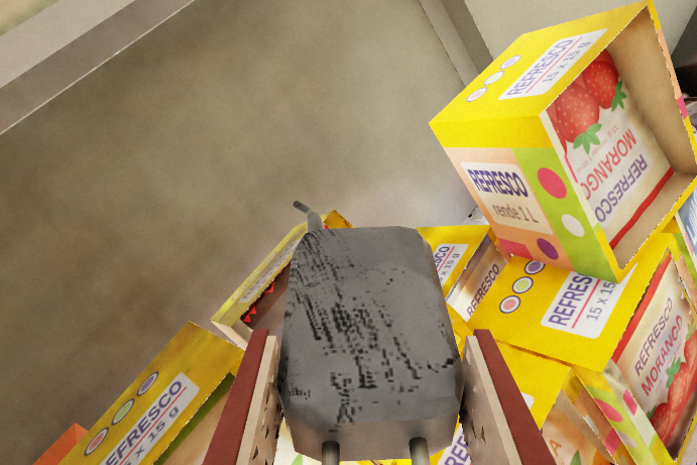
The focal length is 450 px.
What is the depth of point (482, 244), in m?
0.352
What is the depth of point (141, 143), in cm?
37.7
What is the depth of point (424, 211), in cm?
54.9
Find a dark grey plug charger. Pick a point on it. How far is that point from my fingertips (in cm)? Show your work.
Where the fingertips would meet: pixel (370, 369), depth ≈ 10.7 cm
Dark grey plug charger: pixel (358, 319), depth ≈ 10.6 cm
Forward = object depth − fingertip depth = 10.6 − 10.7 = -0.1 cm
Right of the fingertips ≈ -0.3 cm
Down from the fingertips ≈ -1.2 cm
Total distance = √(forward² + right² + down²) = √((-0.1)² + (-0.3)² + (-1.2)²) = 1.2 cm
